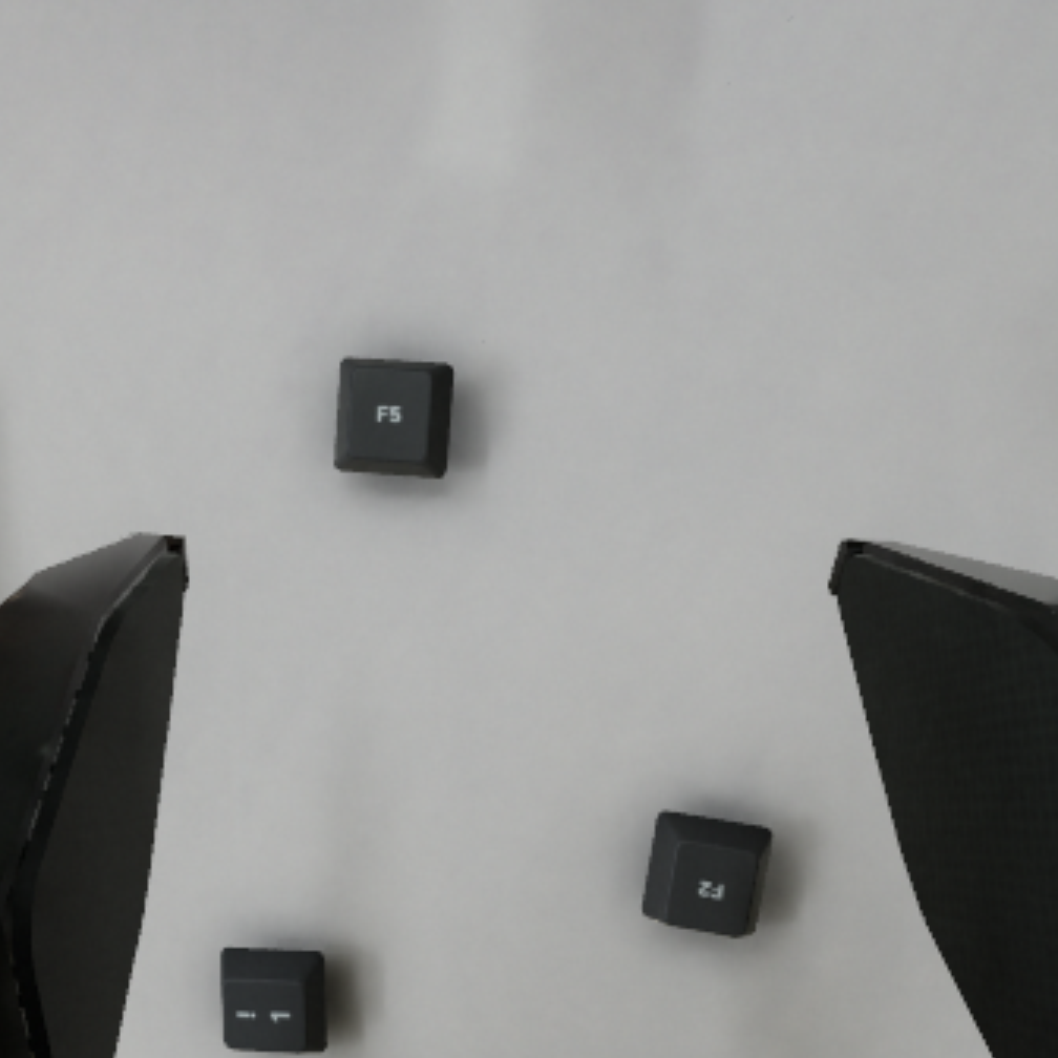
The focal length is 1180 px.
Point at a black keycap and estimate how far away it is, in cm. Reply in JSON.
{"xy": [291, 1021], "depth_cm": 20.0}
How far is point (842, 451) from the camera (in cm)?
18.5
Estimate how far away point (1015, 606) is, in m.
0.08
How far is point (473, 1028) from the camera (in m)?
0.21
